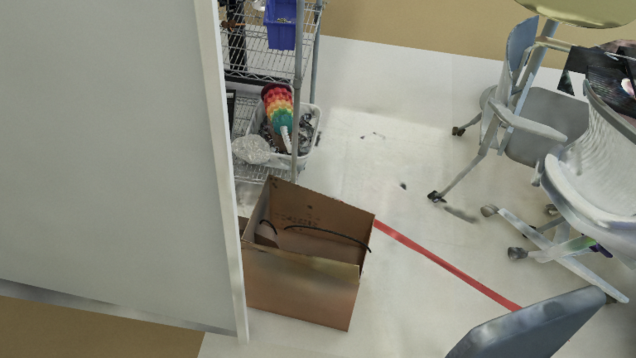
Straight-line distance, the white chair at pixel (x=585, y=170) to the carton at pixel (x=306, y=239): 1.07 m.
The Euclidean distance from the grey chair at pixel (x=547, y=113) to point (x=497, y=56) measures 1.12 m.
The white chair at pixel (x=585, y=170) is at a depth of 1.96 m.
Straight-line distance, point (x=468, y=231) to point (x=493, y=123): 0.57 m.
